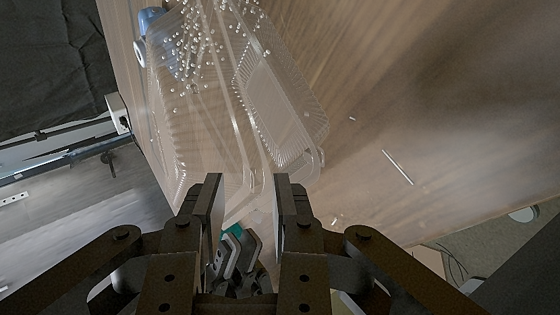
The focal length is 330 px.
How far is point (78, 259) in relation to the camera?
0.300ft

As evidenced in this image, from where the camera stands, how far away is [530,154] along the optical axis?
121 mm

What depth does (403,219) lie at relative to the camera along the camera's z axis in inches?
7.34

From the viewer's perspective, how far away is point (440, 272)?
4.610 feet

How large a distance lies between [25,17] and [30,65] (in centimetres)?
16.5

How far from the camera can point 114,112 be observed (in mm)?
991

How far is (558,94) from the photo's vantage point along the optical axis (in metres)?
0.11

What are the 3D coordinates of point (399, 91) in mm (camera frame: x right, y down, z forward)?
(54, -30, 156)

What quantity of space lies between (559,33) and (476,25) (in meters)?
0.02

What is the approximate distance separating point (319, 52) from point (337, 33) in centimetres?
1.8

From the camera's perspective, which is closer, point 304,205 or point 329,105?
point 304,205

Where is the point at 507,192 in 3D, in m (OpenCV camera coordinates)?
(0.087, 0.014, 0.133)

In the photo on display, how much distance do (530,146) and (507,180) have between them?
0.056 ft

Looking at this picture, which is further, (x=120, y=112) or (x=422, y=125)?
(x=120, y=112)

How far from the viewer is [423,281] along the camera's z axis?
0.09m

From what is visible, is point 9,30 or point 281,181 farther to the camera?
point 9,30

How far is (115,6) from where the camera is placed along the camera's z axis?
588 mm
